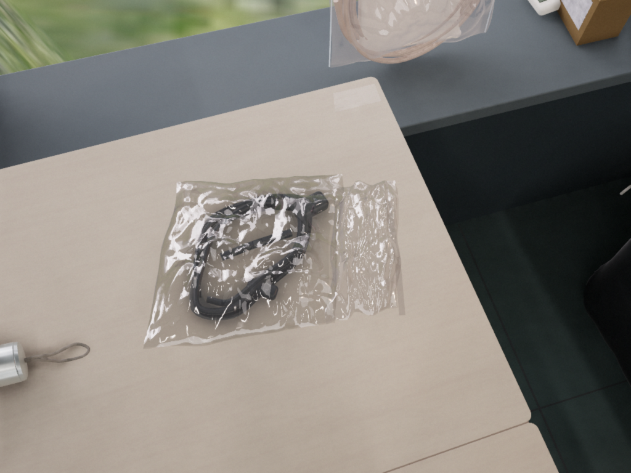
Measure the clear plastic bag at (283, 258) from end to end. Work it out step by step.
Real span ≈ 22.9 cm
Edges: (159, 265), (399, 252)
Apparent span = sqrt((399 - 159)^2 + (265 - 252)^2) = 240 px
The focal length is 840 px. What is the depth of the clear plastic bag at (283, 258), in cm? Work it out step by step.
Depth = focal length * real span / apparent span = 840 * 22.9 / 240 = 80.2 cm
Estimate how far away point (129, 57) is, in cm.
132.1
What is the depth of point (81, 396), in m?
0.75
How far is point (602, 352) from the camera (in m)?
1.61
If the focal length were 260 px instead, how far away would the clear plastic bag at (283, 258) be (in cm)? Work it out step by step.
Depth = focal length * real span / apparent span = 260 * 22.9 / 240 = 24.8 cm
